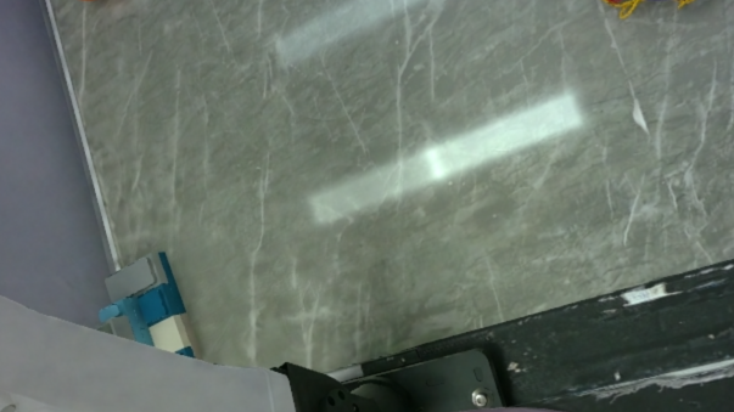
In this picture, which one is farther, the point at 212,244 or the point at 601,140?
the point at 212,244

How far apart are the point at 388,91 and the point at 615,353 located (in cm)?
27.1

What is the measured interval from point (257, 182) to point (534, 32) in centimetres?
27.4

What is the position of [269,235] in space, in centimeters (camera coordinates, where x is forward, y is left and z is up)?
(57.0, 8.8, -2.7)

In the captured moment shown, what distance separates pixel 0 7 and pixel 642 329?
70.9 cm

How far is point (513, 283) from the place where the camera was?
0.476 metres

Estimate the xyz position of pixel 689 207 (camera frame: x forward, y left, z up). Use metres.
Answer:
(0.423, -0.225, -0.001)

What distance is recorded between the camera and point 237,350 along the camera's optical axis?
1.916 ft

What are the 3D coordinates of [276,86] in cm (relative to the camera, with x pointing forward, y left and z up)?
(56.8, 8.0, 10.7)

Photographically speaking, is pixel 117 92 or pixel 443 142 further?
pixel 117 92

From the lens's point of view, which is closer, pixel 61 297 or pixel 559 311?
pixel 559 311

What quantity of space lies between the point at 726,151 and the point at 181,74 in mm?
475

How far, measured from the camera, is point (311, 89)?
553mm

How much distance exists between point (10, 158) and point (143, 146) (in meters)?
0.131

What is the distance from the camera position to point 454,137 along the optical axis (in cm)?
49.7

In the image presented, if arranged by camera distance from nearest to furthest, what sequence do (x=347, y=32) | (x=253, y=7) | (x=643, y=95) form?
(x=643, y=95), (x=347, y=32), (x=253, y=7)

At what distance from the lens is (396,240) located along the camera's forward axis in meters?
0.517

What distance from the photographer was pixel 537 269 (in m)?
0.468

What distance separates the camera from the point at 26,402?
10.28 inches

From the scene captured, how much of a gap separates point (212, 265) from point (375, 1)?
0.283m

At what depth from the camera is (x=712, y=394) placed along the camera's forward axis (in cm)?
41.1

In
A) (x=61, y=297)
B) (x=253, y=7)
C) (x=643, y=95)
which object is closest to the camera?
(x=643, y=95)

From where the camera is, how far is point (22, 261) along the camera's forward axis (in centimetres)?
61.1
